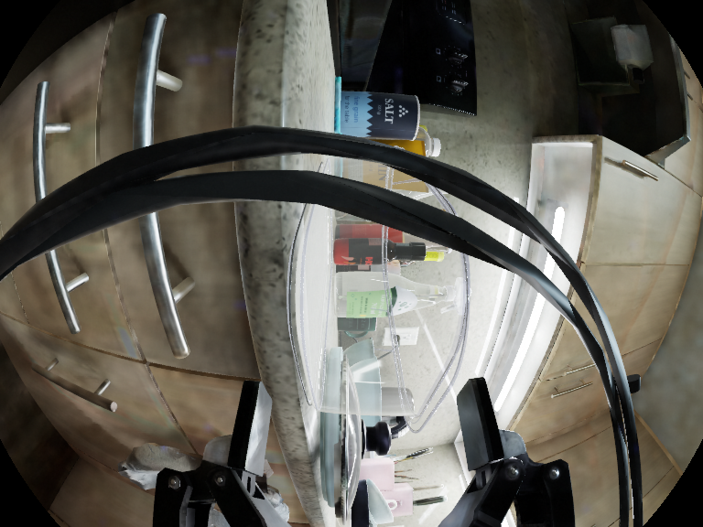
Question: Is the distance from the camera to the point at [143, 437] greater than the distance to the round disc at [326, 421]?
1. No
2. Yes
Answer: 2. Yes

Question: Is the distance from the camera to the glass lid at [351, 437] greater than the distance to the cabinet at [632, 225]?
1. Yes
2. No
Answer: 2. No

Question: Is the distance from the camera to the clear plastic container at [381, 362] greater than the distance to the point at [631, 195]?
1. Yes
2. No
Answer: 2. No

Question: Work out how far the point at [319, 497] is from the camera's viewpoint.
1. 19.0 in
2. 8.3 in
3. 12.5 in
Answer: 2. 8.3 in

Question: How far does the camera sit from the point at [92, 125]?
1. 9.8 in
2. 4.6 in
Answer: 2. 4.6 in

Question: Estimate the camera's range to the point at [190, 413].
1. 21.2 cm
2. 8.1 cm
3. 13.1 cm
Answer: 1. 21.2 cm

